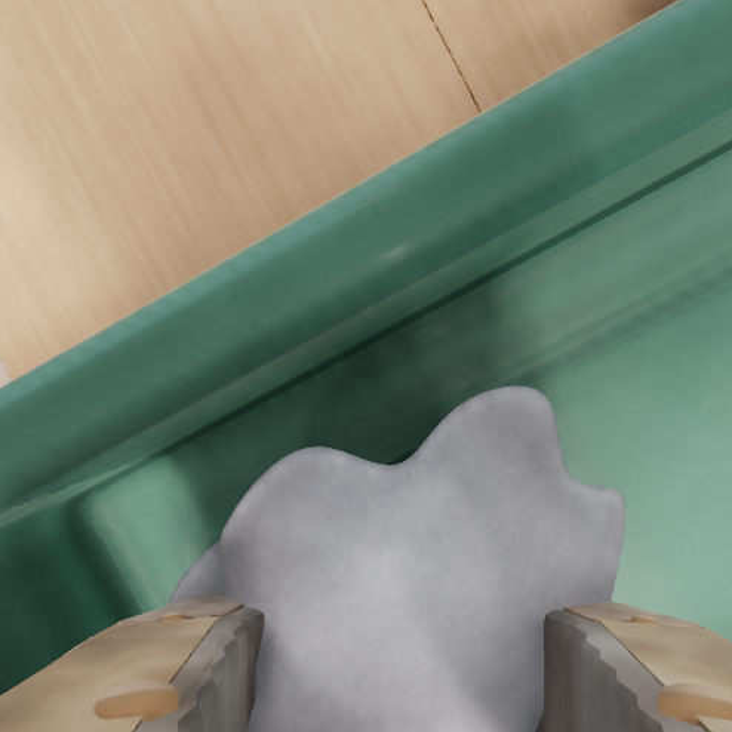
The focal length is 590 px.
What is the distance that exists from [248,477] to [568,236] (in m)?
0.101

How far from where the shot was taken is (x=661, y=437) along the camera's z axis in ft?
0.473

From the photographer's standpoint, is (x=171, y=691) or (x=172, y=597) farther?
(x=172, y=597)

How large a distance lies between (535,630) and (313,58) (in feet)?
0.462

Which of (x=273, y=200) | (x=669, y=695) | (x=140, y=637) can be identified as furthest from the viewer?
(x=273, y=200)

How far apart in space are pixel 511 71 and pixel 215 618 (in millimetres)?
139

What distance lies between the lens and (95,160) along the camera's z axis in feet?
0.530

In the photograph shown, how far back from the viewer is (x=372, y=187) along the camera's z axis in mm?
81

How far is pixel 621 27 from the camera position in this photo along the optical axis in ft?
0.470

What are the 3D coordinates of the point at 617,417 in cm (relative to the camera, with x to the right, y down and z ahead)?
(6.2, 1.3, 14.5)

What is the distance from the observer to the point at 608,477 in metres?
0.146

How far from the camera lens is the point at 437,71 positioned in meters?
0.149

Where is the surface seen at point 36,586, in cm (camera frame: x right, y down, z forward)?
(-7.4, 4.9, 13.8)

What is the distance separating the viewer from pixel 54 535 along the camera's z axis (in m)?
0.149

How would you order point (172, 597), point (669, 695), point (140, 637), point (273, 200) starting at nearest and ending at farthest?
point (669, 695) → point (140, 637) → point (172, 597) → point (273, 200)

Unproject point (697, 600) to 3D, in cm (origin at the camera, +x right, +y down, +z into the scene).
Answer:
(8.3, 5.8, 14.6)

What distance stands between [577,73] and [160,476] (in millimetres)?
135

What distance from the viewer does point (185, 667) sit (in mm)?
63

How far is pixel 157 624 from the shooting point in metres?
0.079

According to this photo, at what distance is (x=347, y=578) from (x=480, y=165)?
0.206 ft

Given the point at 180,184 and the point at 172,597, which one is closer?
the point at 172,597

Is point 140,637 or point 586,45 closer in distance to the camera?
point 140,637

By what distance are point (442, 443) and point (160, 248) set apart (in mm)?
106
